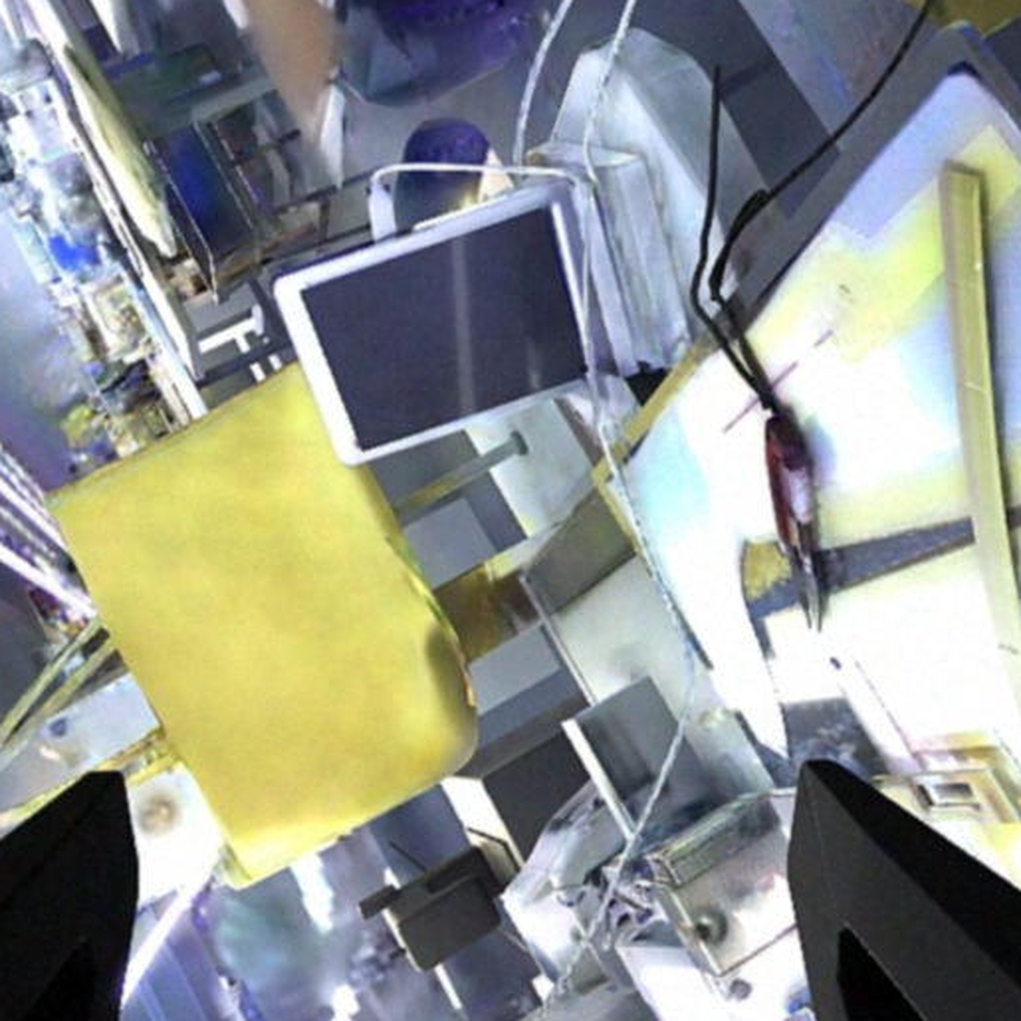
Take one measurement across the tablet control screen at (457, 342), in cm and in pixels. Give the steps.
Actual size ≈ 15.2 cm
Edges: (417, 224), (485, 421)
Apparent size = √((485 − 417)² + (421 − 224)²) = 208 px
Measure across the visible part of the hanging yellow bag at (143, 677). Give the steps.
Actual size ≈ 43.7 cm
Edges: (44, 493), (251, 879)
Apparent size = √((251 − 44)² + (879 − 493)²) = 438 px
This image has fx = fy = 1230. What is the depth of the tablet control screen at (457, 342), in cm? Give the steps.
Distance from the camera = focal length × actual size / apparent size = 1230 × 15.2 / 208 = 89.9 cm
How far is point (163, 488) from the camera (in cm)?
116.2
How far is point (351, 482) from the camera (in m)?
1.081
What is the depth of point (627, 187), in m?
0.803
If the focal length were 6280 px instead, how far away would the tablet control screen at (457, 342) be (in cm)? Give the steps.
Distance from the camera = focal length × actual size / apparent size = 6280 × 15.2 / 208 = 458.9 cm
